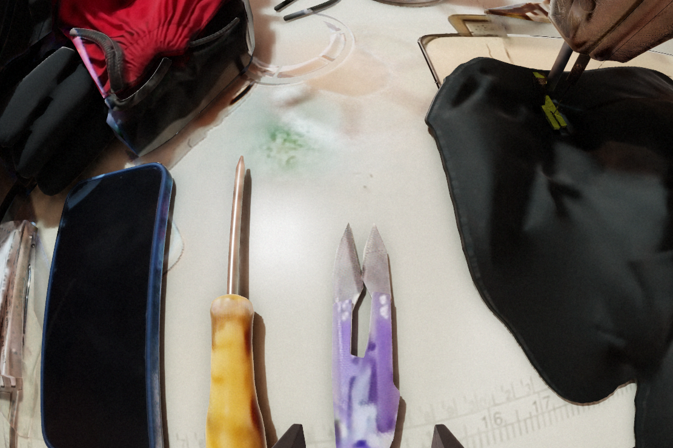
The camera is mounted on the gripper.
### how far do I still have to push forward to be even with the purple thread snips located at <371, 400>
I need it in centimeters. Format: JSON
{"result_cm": 2.6}

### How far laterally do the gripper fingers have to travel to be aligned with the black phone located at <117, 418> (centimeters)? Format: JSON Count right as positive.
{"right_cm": -11.7}

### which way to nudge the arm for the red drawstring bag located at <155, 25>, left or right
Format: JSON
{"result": "left"}

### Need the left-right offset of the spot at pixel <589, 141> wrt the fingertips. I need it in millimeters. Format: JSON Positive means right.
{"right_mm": 134}

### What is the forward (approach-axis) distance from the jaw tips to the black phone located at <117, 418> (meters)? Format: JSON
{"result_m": 0.011}

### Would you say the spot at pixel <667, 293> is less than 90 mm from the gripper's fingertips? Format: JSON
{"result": false}

